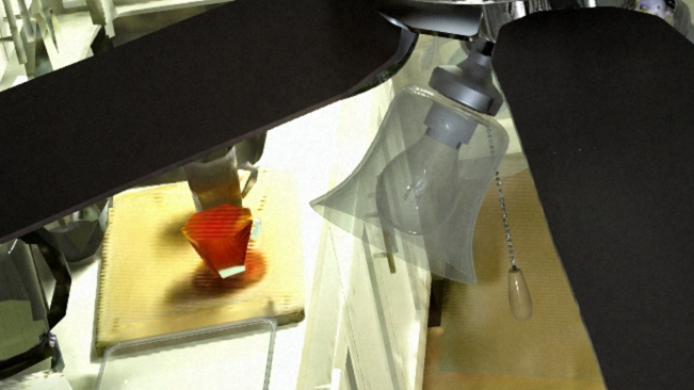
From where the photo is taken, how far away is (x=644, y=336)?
1460mm

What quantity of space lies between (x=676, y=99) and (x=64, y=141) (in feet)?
1.272

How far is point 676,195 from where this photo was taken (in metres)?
1.587

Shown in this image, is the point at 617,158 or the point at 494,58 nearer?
the point at 617,158

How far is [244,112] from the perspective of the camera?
1793 millimetres

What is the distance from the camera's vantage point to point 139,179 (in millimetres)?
1756

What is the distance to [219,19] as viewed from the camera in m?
1.870

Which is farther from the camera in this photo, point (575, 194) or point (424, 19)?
point (424, 19)

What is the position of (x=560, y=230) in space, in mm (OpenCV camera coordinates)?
(116, 19, 1548)

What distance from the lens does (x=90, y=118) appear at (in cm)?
180.9

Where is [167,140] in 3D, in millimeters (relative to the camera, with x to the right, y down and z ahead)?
(-111, -34, 1781)

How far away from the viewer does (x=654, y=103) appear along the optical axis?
1.682m

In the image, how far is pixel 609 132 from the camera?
164.9cm

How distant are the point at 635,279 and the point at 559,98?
8.18 inches

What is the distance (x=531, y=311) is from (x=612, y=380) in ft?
2.031

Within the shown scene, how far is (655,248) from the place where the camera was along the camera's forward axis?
1536 millimetres

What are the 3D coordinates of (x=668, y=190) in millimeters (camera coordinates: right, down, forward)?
(180, -3, 1592)

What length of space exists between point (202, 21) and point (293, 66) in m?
0.084

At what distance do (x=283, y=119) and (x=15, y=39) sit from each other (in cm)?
206.7

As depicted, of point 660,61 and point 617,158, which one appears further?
point 660,61

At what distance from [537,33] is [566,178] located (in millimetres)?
185
